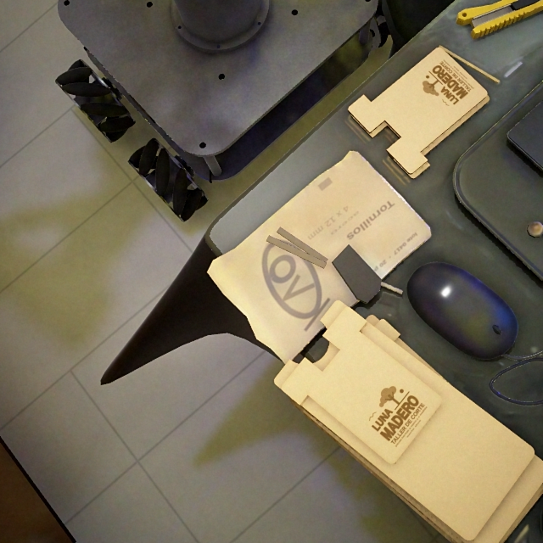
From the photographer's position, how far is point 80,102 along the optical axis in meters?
1.280

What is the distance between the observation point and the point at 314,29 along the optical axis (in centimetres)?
108.8

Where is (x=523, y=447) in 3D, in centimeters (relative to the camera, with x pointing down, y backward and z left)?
(13.7, -44.8, -19.7)

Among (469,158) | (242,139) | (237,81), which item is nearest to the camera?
(469,158)

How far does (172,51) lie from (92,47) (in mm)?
161

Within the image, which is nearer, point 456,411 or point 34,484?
point 456,411

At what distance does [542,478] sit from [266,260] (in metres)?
0.284

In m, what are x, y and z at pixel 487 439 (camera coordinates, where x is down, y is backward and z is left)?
(0.132, -0.452, -0.170)

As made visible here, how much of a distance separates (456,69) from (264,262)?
257 mm

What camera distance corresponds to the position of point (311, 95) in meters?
1.212

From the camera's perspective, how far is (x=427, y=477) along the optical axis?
451mm

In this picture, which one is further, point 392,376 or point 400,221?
point 400,221

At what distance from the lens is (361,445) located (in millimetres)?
460

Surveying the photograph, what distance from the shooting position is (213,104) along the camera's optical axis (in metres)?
1.080

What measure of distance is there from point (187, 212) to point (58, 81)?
0.407 metres

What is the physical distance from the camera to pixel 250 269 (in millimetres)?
517

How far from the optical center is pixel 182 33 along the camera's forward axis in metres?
1.100
